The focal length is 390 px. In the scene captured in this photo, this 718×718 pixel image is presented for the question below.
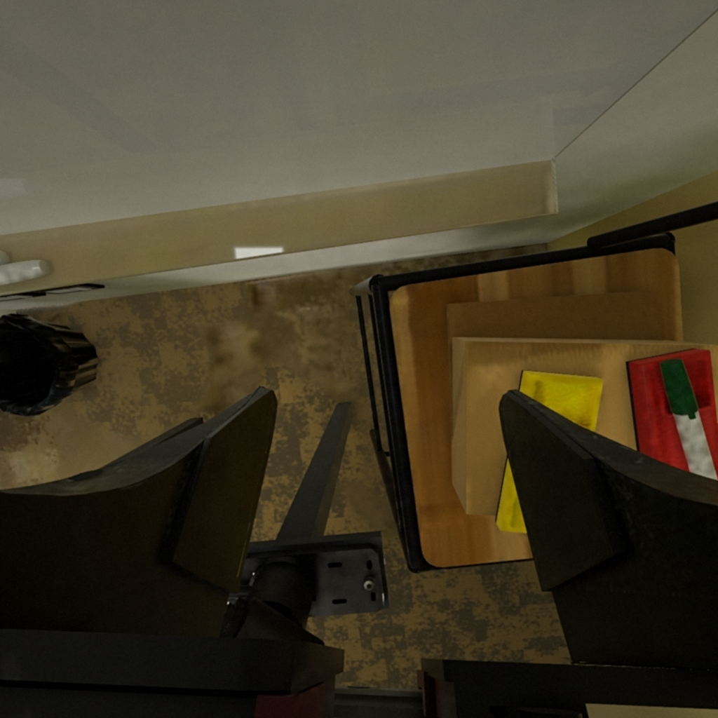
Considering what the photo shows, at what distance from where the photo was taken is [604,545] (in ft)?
0.265

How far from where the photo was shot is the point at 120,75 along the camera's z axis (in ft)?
0.608

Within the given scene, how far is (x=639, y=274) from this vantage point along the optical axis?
40.3cm

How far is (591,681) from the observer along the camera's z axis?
0.213ft

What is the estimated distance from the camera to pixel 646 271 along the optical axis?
40.2 centimetres

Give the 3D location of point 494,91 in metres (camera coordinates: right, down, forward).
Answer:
(0.083, -0.164, 0.239)

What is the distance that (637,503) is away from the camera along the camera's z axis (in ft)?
0.242

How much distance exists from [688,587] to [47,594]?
9.7cm

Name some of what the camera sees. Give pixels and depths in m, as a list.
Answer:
- chair [416, 466]: 0.437 m
- green marker [686, 428]: 0.310 m

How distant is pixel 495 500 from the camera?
0.363 m

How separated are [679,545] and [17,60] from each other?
0.277 metres

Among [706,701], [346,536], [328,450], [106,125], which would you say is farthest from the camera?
[328,450]

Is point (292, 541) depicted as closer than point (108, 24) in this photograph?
No

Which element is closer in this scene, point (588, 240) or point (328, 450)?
point (588, 240)

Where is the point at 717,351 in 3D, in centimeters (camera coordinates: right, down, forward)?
(31.2, -0.6, 33.8)

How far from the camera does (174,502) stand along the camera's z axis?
0.086 meters

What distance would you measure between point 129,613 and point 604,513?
0.313ft

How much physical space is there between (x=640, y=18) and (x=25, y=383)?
1442 millimetres
